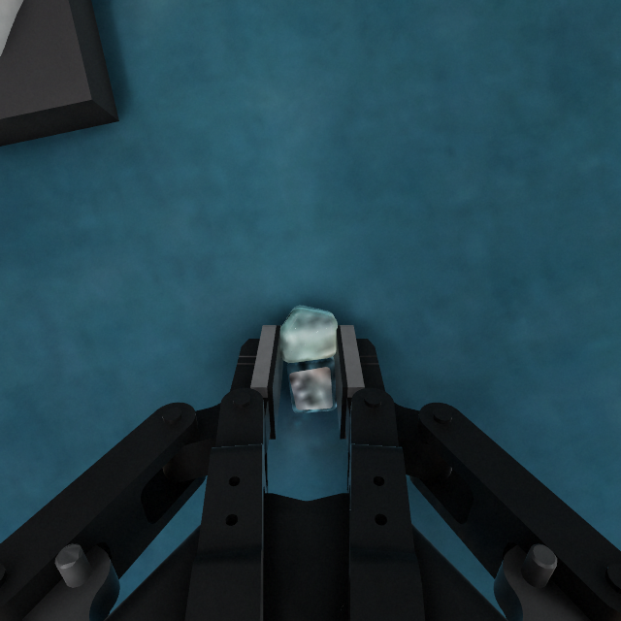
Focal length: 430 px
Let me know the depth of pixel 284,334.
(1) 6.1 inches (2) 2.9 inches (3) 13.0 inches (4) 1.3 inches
(1) 6.1 inches

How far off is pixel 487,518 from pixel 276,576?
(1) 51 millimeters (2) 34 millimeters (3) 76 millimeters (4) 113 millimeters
(1) 51 millimeters

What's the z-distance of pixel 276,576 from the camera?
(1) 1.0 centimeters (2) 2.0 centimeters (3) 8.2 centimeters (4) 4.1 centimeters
(3) 8.2 centimeters

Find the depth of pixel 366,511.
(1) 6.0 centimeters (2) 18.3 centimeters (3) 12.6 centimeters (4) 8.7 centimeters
(4) 8.7 centimeters

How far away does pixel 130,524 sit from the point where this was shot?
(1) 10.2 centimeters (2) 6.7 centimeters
(1) 10.2 centimeters

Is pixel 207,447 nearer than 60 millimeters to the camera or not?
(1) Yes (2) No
(2) No

